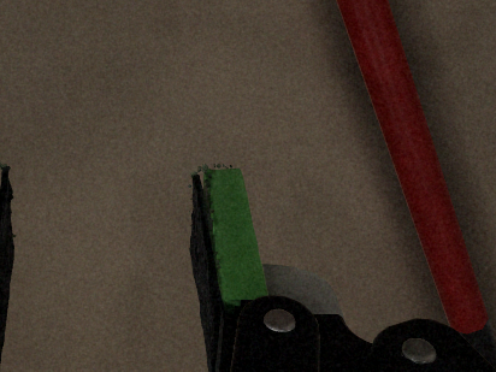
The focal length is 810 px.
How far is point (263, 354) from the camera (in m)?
0.112
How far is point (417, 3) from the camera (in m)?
0.204
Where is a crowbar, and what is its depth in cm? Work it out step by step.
Pixel: (432, 196)
Edge pixels: (392, 161), (434, 147)
Size in the image = √((434 - 392)² + (161 - 147)²) = 44 px
True size ≈ 1.1 cm
Distance from the camera = focal length · true size / size in the image = 810 · 1.1 / 44 = 20.3 cm
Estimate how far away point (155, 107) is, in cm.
21.7
